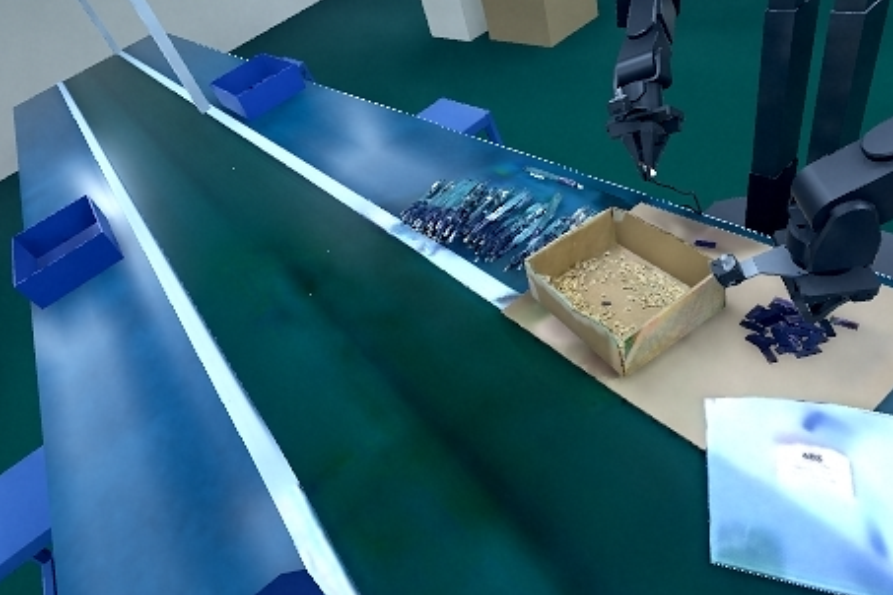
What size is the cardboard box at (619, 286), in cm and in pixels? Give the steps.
True size ~ 19.6 cm
Endpoints: (566, 325), (685, 240)
Apparent size = sqrt((685 - 566)**2 + (325 - 240)**2) = 146 px
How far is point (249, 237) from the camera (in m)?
1.315
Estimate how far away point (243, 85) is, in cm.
213.9
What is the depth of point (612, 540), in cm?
58.3
